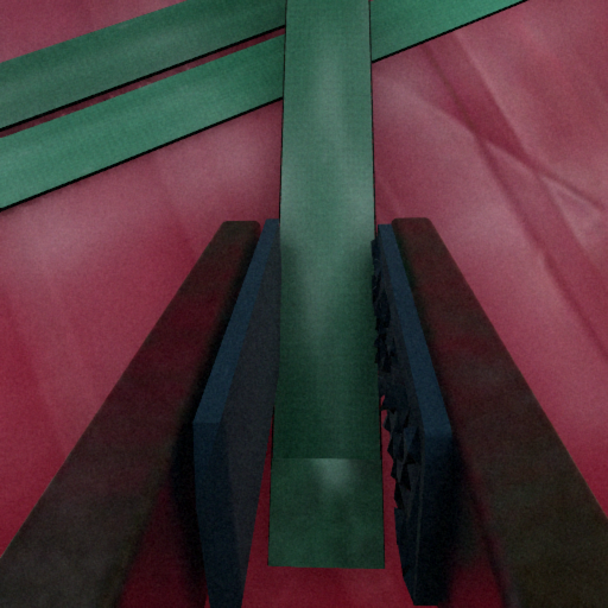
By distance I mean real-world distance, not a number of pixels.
The Euclidean distance from the spot at <43, 73> to the spot at <303, 542> measures 0.111 metres.
From the spot at <361, 140> to the spot at <390, 7> it is 0.065 metres.
Of the spot at <43, 73> and the spot at <361, 140>, the one in front from the camera's view is the spot at <361, 140>.
Of the spot at <280, 71> and the spot at <303, 542>, the lower depth value goes to the spot at <303, 542>.
The picture puts the spot at <390, 7> at a depth of 0.146 metres.
The distance separating the spot at <48, 122> and the spot at <238, 253> is roughly 0.074 metres.
Depth-wise, the spot at <48, 122> exceeds the spot at <238, 253> by 0.049 metres.
